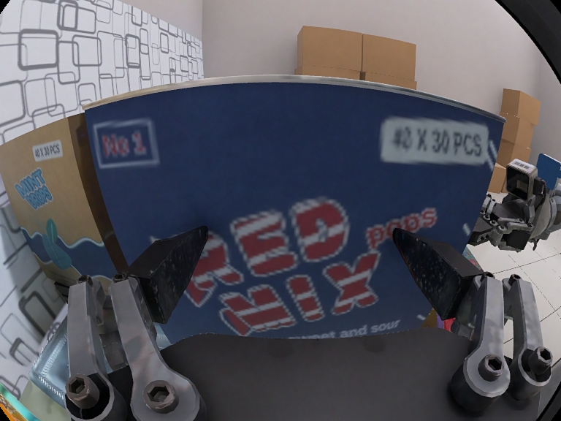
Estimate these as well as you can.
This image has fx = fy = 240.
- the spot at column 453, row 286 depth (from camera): 7 cm
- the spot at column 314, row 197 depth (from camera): 11 cm
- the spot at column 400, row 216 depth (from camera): 12 cm
